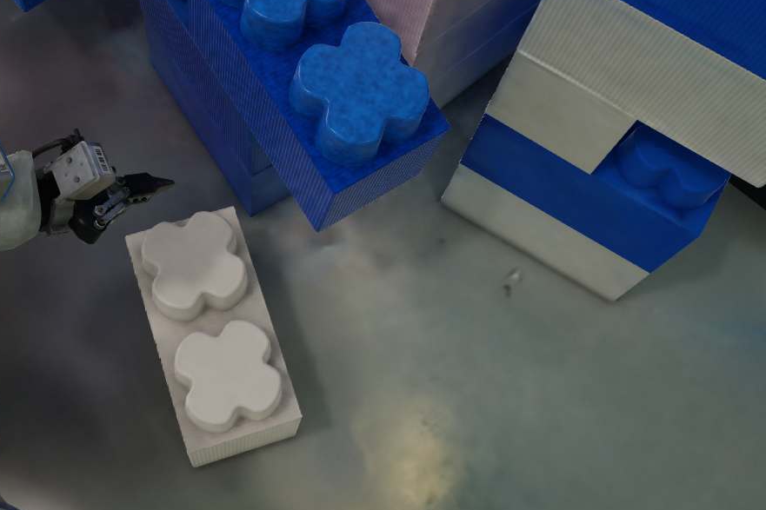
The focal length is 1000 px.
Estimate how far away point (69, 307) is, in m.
1.42
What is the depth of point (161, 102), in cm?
152.7
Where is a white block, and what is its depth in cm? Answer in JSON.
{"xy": [231, 387], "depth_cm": 119.4}
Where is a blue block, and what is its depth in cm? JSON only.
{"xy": [368, 142], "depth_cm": 97.9}
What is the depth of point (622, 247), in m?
1.32
